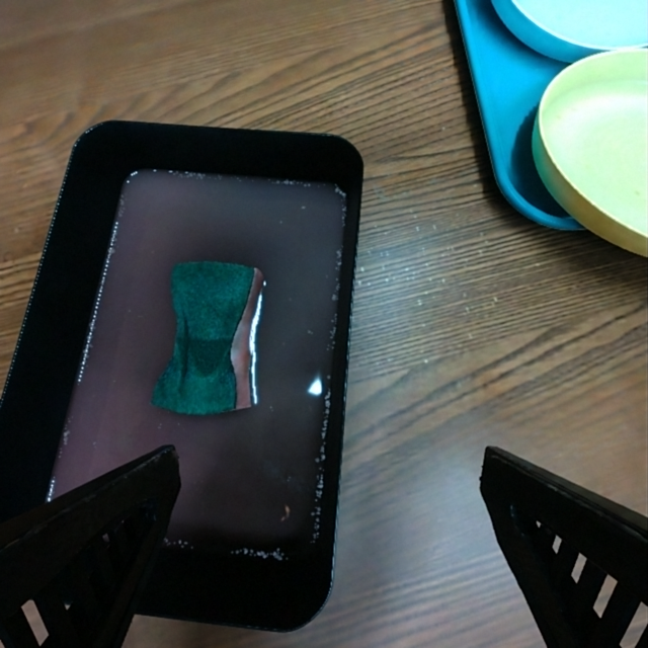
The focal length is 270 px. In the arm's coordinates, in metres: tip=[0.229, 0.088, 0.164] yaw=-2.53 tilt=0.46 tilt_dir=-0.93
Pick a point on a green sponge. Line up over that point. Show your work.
Green sponge: at (231, 302)
Where the gripper would land: (327, 413)
Offset right in the image ≈ -0.059 m
Offset up in the image ≈ 0.069 m
Image right, in the arm's axes = (cos(yaw), sin(yaw)) = (cos(-2.53), sin(-2.53)) = (-0.819, -0.574)
Image up, in the arm's axes = (-sin(yaw), cos(yaw)) = (0.574, -0.819)
Move = offset right · image right + offset up · image up = -0.059 · (-0.819, -0.574) + 0.069 · (0.574, -0.819) = (0.088, -0.023) m
Target = tip + move = (0.229, 0.088) + (0.088, -0.023) = (0.317, 0.065) m
Length of the move = √(0.088² + (-0.023)²) = 0.091 m
Lined up before moving (within 0.02 m)? 0.091 ≥ 0.02, so no
